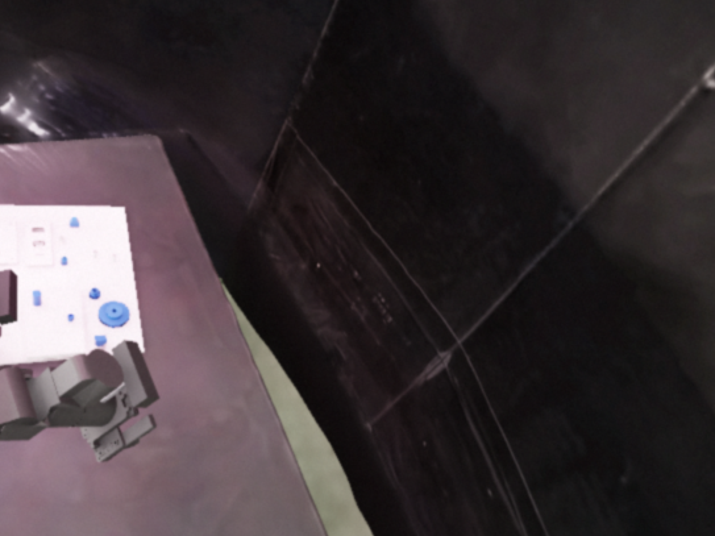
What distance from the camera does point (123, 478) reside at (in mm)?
1089

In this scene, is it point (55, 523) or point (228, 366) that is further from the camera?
point (228, 366)

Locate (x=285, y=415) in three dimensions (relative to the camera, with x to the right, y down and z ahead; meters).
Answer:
(-0.254, 0.515, 2.093)

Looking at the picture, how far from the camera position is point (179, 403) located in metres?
1.210

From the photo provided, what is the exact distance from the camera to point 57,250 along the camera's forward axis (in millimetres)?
1294

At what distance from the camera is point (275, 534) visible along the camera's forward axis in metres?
1.136

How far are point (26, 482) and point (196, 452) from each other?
0.295 m

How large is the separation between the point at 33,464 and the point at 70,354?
21.5 centimetres

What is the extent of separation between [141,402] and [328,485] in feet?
4.452

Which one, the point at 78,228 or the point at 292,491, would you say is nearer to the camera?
the point at 292,491

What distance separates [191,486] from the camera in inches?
44.37

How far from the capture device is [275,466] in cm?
121.0

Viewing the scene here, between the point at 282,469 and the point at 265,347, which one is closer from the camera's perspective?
the point at 282,469

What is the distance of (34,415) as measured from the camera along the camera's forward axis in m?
0.697

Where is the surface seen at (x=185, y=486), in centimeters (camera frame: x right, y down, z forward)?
(-32.6, 41.2, 112.2)

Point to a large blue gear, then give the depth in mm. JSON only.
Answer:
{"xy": [111, 311], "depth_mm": 1240}

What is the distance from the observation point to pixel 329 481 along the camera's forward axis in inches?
79.42

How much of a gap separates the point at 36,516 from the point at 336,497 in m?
1.151
